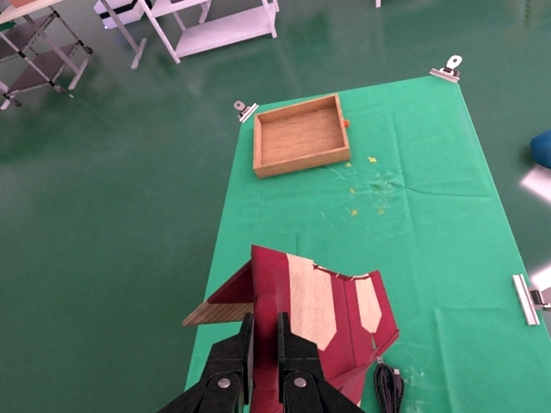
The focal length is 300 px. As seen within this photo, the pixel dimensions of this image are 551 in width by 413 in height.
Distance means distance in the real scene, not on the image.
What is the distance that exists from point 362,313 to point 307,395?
26.0 centimetres

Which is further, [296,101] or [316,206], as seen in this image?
[296,101]

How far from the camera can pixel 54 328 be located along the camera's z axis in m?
1.564

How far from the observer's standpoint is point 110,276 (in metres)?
1.638

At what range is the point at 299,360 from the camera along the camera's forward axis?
4.51 inches

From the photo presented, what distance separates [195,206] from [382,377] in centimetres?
144.0

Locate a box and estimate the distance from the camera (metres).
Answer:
[294, 127], 0.826 metres

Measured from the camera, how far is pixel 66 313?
5.220ft

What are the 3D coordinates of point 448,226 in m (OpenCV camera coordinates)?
(0.329, 0.039, 0.570)

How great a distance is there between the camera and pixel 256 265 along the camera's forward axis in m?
0.175

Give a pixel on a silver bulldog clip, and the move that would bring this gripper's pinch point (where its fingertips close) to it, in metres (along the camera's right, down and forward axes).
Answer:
(241,115), offset (-0.103, -0.348, 0.790)

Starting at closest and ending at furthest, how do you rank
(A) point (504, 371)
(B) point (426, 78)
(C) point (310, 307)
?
1. (C) point (310, 307)
2. (A) point (504, 371)
3. (B) point (426, 78)

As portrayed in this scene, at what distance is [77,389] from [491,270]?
1.675 m

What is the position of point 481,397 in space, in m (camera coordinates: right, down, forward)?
(0.296, 0.274, 0.430)

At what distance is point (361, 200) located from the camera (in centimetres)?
65.4

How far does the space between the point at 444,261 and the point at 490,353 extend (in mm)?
152

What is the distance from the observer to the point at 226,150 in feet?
6.269

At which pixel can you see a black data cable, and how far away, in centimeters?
[391,398], 44.7 centimeters

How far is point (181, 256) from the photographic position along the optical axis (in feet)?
5.159
